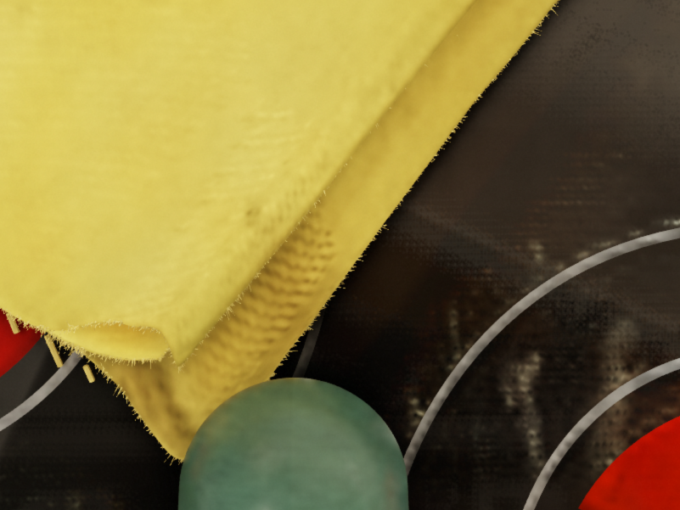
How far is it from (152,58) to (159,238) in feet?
0.07

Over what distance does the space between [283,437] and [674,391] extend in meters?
0.05

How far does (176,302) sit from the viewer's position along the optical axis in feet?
0.31

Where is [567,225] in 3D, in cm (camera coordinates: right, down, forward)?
(2.6, -0.3, 10.7)

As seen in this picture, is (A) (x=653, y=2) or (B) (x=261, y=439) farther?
(A) (x=653, y=2)

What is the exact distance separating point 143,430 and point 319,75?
4.4 cm

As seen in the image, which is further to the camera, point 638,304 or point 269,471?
point 638,304

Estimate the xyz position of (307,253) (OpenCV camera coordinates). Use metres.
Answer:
(-0.004, 0.000, 0.099)

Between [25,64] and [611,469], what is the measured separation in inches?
3.14

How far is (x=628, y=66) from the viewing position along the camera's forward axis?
0.11 meters

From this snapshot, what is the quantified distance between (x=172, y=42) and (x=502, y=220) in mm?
42

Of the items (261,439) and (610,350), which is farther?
(610,350)

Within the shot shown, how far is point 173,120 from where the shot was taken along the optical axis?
0.10 metres

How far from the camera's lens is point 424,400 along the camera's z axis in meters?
0.10

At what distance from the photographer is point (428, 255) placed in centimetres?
10.6

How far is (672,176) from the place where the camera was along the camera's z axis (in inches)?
4.24

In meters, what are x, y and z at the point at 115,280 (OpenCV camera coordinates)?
(-0.023, 0.003, 0.094)

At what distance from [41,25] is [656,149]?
71 mm

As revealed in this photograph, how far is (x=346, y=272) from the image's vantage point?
101 millimetres

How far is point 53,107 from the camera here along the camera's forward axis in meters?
0.10

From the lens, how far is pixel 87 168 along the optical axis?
0.316 feet
